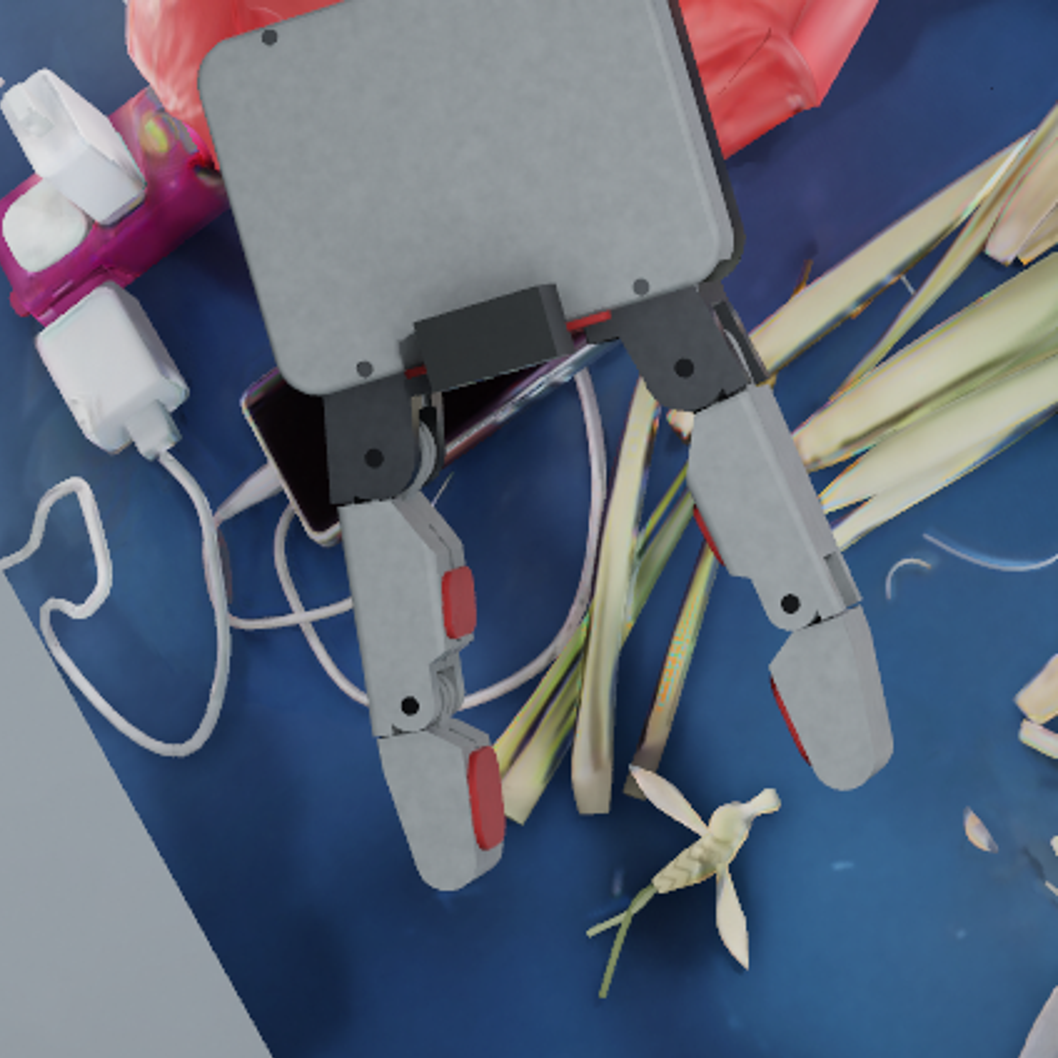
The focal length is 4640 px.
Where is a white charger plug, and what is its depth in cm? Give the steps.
Location: (111, 388)
Endpoints: (62, 395), (159, 339)
Apparent size = √((159 - 62)² + (395 - 339)²) = 112 px
Real size ≈ 4.5 cm
Distance from the camera = focal length · real size / apparent size = 4640 · 4.5 / 112 = 186.4 cm
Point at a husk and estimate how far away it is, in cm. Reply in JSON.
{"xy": [547, 739], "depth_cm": 171.4}
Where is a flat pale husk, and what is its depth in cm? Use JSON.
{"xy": [822, 308], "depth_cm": 171.8}
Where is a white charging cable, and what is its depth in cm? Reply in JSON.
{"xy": [600, 472], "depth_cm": 174.5}
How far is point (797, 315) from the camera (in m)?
1.722
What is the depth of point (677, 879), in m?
1.670
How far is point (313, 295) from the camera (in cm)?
141.9
